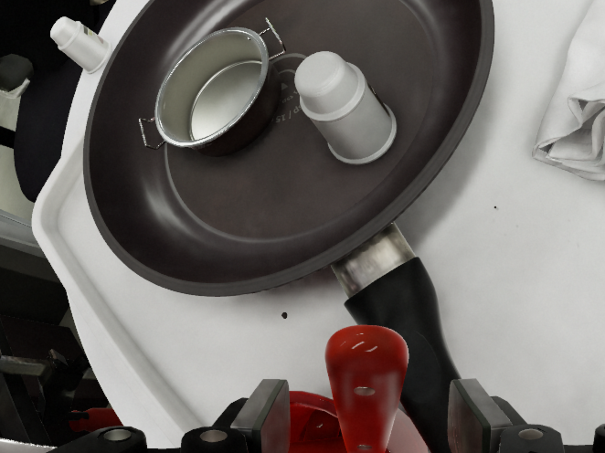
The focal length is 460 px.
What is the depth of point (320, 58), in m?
0.228
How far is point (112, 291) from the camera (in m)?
0.330
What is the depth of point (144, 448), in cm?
7.1
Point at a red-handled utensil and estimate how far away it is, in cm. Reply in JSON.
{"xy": [365, 426], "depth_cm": 12.0}
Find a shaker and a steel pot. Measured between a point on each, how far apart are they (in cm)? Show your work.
Shaker: at (359, 127), depth ≈ 25.2 cm
Steel pot: at (230, 88), depth ≈ 34.3 cm
Offset in the image plane ≈ 11.3 cm
Depth offset = 34.3 - 25.2 = 9.1 cm
Distance = √(offset in the image plane² + depth offset²) = √(11.3² + 9.1²) = 14.5 cm
